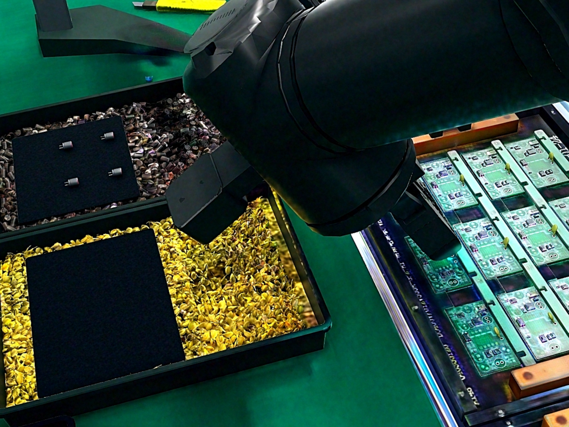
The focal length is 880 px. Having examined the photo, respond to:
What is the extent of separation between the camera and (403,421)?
0.615 meters

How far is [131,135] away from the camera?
33.56 inches

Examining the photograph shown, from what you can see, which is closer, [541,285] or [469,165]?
[541,285]

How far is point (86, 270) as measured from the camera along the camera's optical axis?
71.7 centimetres

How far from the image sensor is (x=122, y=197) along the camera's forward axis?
2.560 feet

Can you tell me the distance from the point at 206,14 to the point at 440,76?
0.733 meters

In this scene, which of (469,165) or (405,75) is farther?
(469,165)

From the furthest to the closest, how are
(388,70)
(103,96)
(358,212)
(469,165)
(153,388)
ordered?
1. (103,96)
2. (469,165)
3. (153,388)
4. (358,212)
5. (388,70)

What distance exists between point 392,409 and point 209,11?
58.4 centimetres

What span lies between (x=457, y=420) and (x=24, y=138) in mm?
493

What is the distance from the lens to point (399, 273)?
2.340ft

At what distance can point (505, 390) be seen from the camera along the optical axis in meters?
0.639

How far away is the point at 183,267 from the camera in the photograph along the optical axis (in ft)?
2.341

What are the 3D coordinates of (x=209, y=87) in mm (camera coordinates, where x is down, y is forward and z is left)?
(-62, 434, 37)

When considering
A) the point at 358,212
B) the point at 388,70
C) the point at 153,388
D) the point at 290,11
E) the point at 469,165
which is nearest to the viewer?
the point at 388,70

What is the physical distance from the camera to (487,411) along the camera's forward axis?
2.022 ft

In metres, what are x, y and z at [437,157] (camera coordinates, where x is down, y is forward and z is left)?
(-0.053, 0.832, -0.145)

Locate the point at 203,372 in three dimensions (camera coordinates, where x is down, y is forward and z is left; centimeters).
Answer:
(11.7, 64.5, 5.9)

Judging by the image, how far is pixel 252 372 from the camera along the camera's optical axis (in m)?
0.660

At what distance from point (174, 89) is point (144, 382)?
1.174 ft

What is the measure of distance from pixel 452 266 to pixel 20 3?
2.178 feet

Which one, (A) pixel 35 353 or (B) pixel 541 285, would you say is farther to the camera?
(B) pixel 541 285
